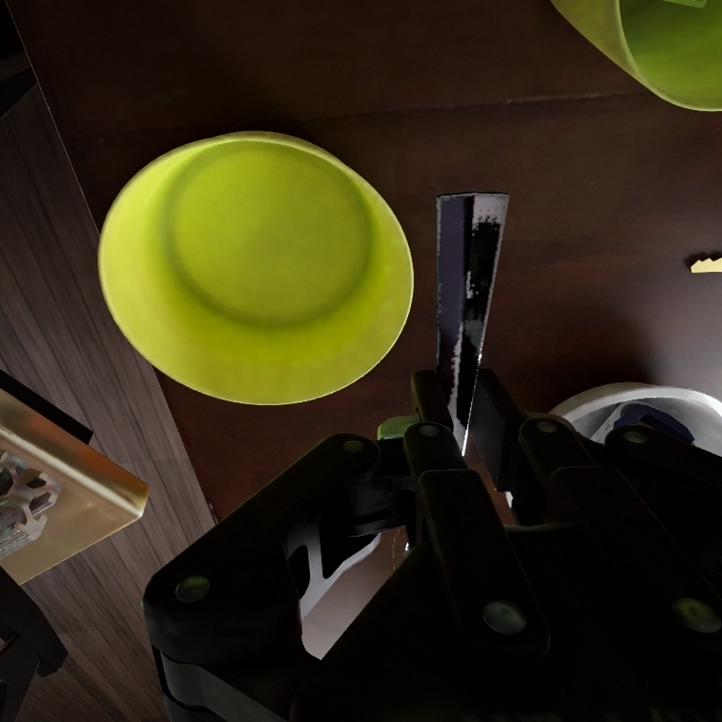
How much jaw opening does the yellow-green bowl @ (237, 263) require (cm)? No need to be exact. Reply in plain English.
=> 12 cm
